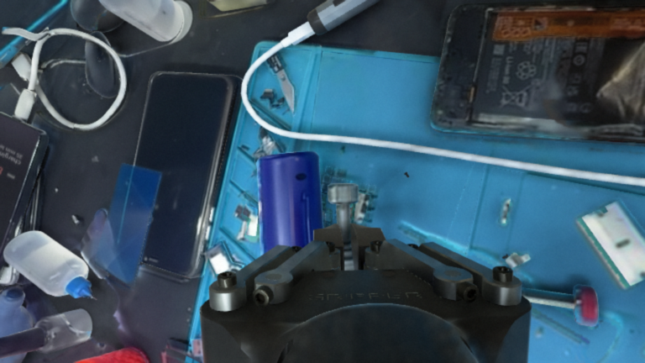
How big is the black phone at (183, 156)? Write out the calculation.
True span ≈ 14.9 cm
Edge pixels: (162, 269), (199, 73)
Span in the image = √((199 - 162)² + (269 - 73)²) = 199 px
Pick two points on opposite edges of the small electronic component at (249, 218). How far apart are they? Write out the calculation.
True span ≈ 2.0 cm
Edge pixels: (248, 235), (251, 206)
Span in the image = √((251 - 248)² + (235 - 206)²) = 29 px
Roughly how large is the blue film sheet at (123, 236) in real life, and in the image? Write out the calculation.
True span ≈ 8.7 cm
Edge pixels: (114, 275), (141, 167)
Span in the image = √((141 - 114)² + (275 - 167)²) = 111 px
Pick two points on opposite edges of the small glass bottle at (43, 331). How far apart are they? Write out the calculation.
True span ≈ 2.6 cm
Edge pixels: (39, 319), (50, 352)
Span in the image = √((50 - 39)² + (352 - 319)²) = 35 px
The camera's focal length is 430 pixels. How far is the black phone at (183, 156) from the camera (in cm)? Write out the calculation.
Distance from the camera = focal length × true span / span in the image = 430 × 14.9 / 199 = 32.2 cm
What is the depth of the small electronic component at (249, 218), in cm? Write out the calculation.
Distance from the camera = focal length × true span / span in the image = 430 × 2.0 / 29 = 29.7 cm
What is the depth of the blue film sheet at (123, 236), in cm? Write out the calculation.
Distance from the camera = focal length × true span / span in the image = 430 × 8.7 / 111 = 33.7 cm
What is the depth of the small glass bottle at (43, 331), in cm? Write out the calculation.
Distance from the camera = focal length × true span / span in the image = 430 × 2.6 / 35 = 31.9 cm
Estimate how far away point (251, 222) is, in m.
0.30
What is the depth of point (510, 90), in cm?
23.8
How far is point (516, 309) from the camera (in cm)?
11.4
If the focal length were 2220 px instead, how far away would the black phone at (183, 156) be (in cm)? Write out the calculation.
Distance from the camera = focal length × true span / span in the image = 2220 × 14.9 / 199 = 166.2 cm
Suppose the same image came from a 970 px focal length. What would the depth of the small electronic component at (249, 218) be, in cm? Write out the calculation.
Distance from the camera = focal length × true span / span in the image = 970 × 2.0 / 29 = 66.9 cm
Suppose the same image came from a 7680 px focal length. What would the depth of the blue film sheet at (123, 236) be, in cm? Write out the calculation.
Distance from the camera = focal length × true span / span in the image = 7680 × 8.7 / 111 = 601.9 cm
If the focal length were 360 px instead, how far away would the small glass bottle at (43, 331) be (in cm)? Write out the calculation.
Distance from the camera = focal length × true span / span in the image = 360 × 2.6 / 35 = 26.7 cm
